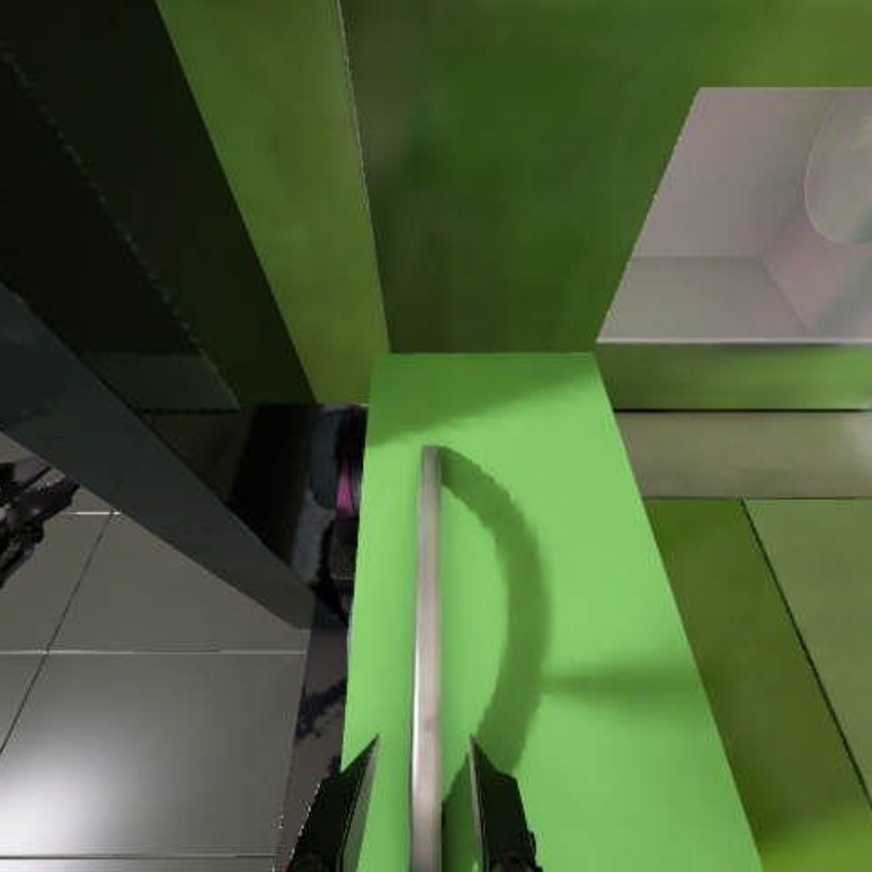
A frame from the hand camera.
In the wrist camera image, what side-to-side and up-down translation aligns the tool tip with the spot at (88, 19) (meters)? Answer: Correction is 0.167 m to the left and 0.318 m up.
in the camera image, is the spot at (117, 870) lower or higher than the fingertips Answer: In the camera image, the spot at (117, 870) appears lower than the fingertips.
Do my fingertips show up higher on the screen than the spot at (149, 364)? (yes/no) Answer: No.
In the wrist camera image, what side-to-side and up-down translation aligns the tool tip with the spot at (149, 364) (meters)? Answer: Correction is 0.166 m to the left and 0.159 m up.
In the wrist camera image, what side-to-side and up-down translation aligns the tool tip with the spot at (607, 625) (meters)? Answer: Correction is 0.089 m to the right and 0.020 m up.
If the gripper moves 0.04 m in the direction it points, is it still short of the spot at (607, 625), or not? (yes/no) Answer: yes
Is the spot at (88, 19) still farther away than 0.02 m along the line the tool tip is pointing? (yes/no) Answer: yes
